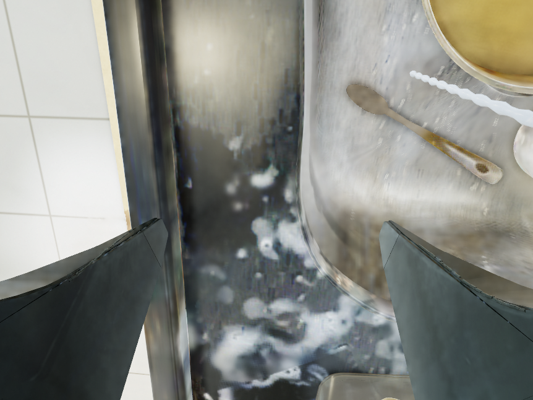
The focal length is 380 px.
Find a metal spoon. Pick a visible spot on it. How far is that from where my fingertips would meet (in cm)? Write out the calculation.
Where the fingertips would meet: at (272, 216), depth ≈ 14.6 cm
Metal spoon: at (486, 168), depth ≈ 39.4 cm
Forward = object depth - fingertip depth = 39.4 - 14.6 = 24.8 cm
Right of the fingertips ≈ 21.0 cm
Down from the fingertips ≈ -2.2 cm
Straight-line distance = √(forward² + right² + down²) = √(24.8² + 21.0² + (-2.2)²) = 32.6 cm
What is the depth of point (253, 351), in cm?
28.3
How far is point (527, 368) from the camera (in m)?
0.065
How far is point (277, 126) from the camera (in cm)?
22.4
